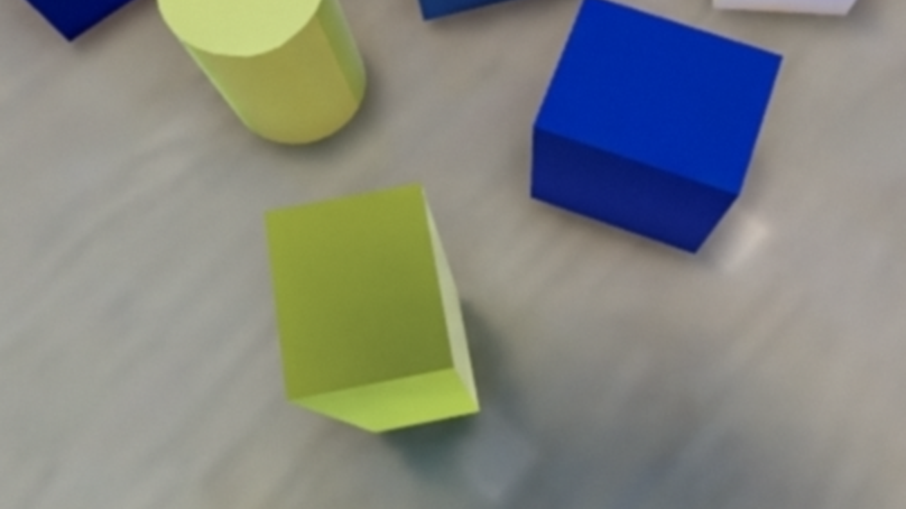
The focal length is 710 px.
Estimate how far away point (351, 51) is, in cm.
14.0
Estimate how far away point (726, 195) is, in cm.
11.6
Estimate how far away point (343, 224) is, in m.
0.089
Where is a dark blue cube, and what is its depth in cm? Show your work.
Position in the image: (690, 114)
Opposite edges: (615, 227), (679, 23)
Size in pixels = √((679 - 615)² + (227 - 23)²) = 214 px
Physical size ≈ 3.9 cm
Distance = focal length · physical size / size in pixels = 710 · 3.9 / 214 = 12.9 cm
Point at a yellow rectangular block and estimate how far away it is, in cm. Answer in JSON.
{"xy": [372, 273], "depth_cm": 8.7}
